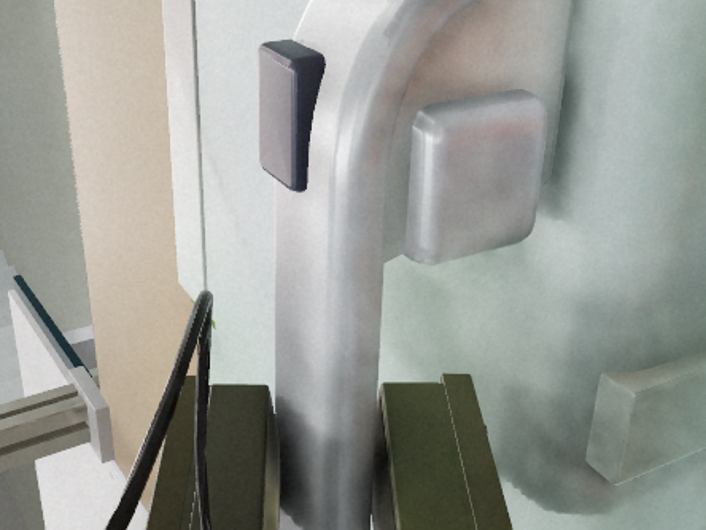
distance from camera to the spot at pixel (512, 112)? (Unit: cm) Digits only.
11.8
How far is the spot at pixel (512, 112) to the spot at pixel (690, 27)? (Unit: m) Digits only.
0.023
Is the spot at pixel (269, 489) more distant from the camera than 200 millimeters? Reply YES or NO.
NO
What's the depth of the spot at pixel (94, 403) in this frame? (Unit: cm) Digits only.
77.6
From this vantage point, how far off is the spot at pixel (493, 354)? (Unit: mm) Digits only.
155
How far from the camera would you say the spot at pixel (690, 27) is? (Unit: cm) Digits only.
11.4
